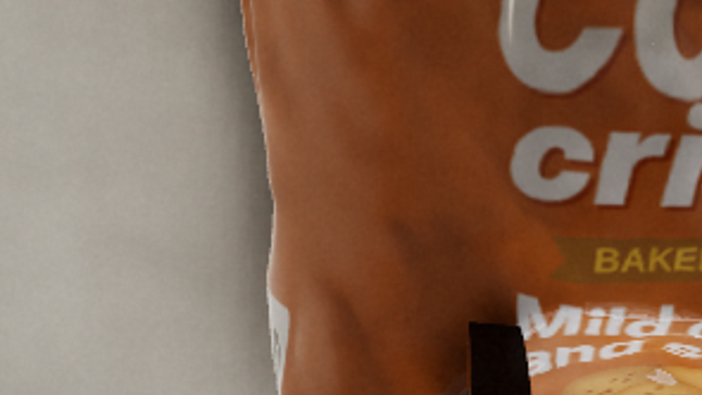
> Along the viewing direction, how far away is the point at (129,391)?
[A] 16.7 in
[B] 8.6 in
B
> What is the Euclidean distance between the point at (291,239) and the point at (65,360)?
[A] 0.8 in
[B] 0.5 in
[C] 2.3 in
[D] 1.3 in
C
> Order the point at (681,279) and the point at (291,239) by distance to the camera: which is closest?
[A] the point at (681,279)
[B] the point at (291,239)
A
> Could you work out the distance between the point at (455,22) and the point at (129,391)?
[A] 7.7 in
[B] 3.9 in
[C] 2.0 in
B
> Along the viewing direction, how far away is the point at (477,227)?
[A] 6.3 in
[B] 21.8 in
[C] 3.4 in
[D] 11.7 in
A
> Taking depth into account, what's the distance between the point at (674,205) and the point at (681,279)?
0.4 in.
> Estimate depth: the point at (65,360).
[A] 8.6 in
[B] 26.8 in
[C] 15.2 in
A
